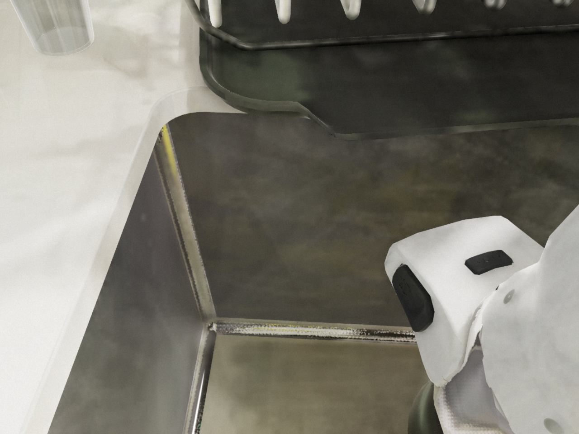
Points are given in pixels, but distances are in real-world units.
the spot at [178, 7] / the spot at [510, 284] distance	27.7 cm.
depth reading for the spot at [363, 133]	25.4 cm.
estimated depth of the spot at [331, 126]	25.7 cm.
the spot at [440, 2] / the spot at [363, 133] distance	14.9 cm.
